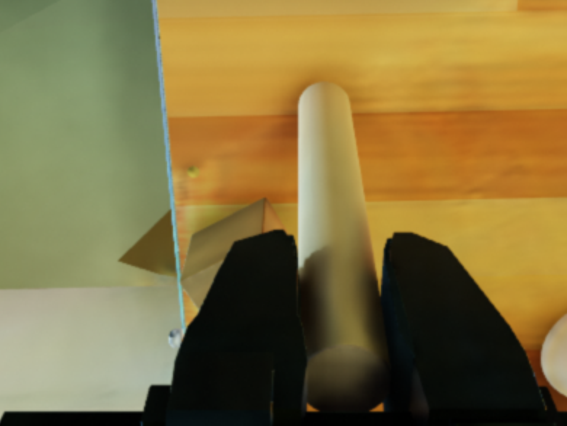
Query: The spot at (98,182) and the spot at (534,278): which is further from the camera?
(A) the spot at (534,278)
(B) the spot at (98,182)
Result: B
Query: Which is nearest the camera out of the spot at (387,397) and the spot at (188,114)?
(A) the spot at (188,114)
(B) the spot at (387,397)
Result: B
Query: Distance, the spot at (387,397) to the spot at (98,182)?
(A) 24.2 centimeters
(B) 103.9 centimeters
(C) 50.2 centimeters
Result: A
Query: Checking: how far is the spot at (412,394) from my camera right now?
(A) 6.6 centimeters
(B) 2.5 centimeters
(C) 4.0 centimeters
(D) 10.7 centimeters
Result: D
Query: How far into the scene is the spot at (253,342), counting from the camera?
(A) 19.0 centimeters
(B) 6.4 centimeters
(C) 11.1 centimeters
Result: C
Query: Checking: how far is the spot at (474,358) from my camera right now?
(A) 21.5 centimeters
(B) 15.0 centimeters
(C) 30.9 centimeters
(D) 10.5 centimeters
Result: D
